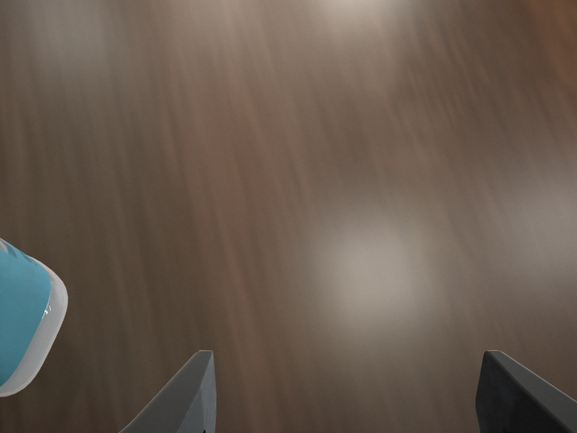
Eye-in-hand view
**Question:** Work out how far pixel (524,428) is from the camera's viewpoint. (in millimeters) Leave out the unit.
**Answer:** 101

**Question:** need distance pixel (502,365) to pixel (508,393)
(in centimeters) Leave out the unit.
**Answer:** 0.6

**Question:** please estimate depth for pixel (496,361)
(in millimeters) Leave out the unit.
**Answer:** 114

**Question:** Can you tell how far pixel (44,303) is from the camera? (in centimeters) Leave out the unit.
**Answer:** 22.9

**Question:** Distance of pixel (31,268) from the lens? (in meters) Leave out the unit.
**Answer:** 0.219

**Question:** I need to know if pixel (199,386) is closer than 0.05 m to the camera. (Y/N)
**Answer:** N

